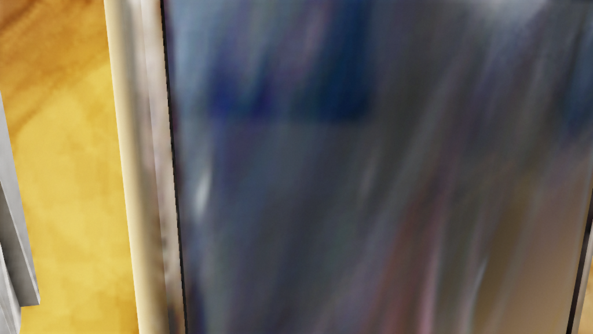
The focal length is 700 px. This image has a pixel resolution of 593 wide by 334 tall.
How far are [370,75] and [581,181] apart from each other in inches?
2.05

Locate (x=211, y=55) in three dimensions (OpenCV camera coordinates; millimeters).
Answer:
(-9, -12, 77)

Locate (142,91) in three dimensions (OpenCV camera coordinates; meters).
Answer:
(-0.016, -0.008, 0.074)

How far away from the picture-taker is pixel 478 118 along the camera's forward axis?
0.333 feet

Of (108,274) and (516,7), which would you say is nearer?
(516,7)

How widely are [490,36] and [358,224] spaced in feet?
0.104

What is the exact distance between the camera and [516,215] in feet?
0.375

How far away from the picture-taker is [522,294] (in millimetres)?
123

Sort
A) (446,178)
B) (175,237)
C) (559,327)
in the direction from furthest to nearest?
(559,327)
(446,178)
(175,237)

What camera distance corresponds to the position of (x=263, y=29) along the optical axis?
3.11 inches

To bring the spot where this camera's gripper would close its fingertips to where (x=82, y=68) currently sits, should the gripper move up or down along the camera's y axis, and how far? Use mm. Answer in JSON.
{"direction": "up", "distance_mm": 23}

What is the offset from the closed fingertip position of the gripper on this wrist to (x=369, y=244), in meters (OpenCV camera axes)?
(0.003, 0.008, 0.026)

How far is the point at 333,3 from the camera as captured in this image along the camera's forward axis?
8.3 centimetres

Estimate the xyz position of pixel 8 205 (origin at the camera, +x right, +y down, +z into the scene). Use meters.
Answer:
(-0.029, 0.004, 0.070)

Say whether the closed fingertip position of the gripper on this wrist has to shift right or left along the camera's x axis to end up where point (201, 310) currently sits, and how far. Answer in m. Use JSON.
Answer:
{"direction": "left", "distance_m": 0.019}

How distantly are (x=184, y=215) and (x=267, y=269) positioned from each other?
0.050 ft

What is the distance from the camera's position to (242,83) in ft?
0.263

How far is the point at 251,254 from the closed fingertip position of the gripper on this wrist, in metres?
0.022

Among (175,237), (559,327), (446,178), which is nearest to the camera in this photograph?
(175,237)

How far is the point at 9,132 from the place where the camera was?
13.4 cm

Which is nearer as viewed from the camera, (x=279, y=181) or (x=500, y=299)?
(x=279, y=181)

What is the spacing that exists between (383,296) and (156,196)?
42mm

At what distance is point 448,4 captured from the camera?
0.091 meters

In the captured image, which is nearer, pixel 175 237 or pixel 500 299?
pixel 175 237

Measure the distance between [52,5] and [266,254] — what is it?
7.7 cm

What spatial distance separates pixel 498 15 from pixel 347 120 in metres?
0.027

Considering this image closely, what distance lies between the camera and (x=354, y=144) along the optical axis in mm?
92
